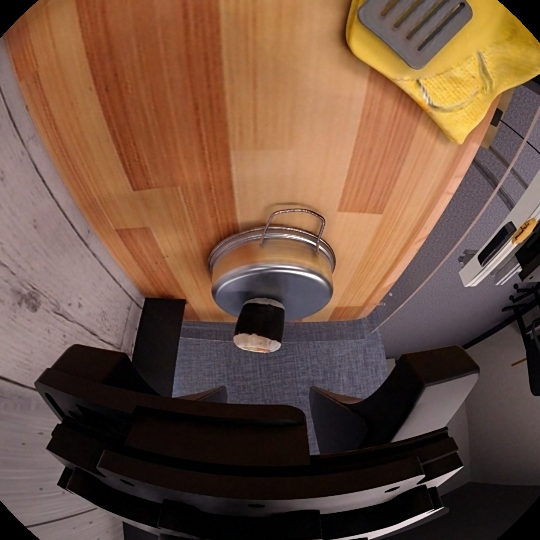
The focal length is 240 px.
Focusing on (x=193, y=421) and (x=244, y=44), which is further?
(x=244, y=44)

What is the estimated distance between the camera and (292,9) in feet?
0.17

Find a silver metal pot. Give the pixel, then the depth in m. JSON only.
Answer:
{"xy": [260, 263], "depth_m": 0.139}

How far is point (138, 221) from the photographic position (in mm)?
142

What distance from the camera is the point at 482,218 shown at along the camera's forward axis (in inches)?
35.01

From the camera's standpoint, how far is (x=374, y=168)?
0.368 feet

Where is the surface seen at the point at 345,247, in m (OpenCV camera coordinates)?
(0.054, -0.016, 0.168)

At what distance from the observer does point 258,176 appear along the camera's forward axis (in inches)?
4.67

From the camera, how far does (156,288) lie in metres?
0.21

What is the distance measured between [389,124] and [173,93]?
97mm

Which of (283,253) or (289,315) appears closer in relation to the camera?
(283,253)

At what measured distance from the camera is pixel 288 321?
7.99 inches

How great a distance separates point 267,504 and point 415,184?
15.1 cm

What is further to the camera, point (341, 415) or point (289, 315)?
point (289, 315)

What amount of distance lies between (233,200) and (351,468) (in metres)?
0.13

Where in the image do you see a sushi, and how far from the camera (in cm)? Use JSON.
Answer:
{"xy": [253, 330], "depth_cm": 15.1}

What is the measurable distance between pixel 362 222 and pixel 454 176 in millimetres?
68

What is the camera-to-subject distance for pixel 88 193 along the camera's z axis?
0.12m

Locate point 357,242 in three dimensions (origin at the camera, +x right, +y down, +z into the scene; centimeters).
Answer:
(6.1, -1.9, 16.3)
